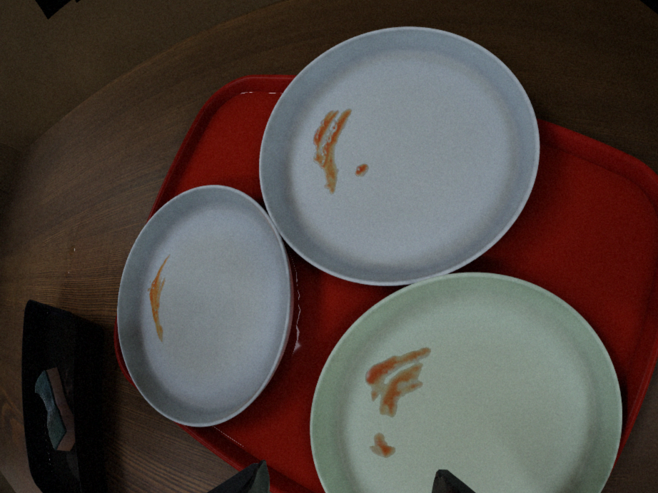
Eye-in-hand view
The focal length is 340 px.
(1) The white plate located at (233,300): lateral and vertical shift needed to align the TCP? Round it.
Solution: 0.09 meters to the left, then 0.01 meters up.
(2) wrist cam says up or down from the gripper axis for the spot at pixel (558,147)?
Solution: Up.
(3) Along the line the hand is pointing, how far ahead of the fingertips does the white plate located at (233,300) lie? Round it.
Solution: About 0.16 meters.
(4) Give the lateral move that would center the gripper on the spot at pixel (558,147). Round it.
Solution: 0.13 meters to the right.
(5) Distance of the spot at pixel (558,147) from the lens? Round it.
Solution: About 0.19 meters.
